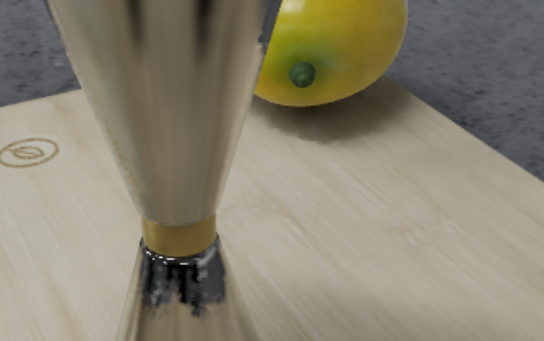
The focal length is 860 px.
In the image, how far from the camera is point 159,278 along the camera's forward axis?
0.506 ft

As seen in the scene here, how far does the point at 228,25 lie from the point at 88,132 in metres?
0.179

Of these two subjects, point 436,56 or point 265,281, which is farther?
point 436,56

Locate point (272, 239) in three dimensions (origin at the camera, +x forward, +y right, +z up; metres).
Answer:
(0.240, 0.000, -0.019)

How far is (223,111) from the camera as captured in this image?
13.2 centimetres

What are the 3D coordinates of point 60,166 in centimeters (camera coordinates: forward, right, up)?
(27.1, -6.7, 0.1)

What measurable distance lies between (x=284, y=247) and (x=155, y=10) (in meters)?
0.131

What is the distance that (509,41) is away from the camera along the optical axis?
405 mm

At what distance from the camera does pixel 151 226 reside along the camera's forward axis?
15.1cm

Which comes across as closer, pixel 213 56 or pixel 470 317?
pixel 213 56

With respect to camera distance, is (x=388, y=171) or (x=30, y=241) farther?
(x=388, y=171)

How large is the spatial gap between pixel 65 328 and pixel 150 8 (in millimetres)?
116

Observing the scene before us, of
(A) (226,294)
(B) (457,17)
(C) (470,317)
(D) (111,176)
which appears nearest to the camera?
(A) (226,294)

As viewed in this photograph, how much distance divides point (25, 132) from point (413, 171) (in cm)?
12.9

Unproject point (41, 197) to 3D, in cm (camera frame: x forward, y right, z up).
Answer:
(25.6, -6.9, -0.8)

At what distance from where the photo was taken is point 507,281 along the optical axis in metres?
0.227

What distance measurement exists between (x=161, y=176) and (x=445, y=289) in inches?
4.27

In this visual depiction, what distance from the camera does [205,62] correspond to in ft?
0.403

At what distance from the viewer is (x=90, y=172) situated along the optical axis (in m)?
0.268

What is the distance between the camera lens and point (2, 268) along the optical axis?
226 mm

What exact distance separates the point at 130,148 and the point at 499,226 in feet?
0.463

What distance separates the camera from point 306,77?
0.855ft

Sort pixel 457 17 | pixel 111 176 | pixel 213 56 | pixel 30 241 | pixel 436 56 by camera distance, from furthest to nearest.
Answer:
pixel 457 17 → pixel 436 56 → pixel 111 176 → pixel 30 241 → pixel 213 56
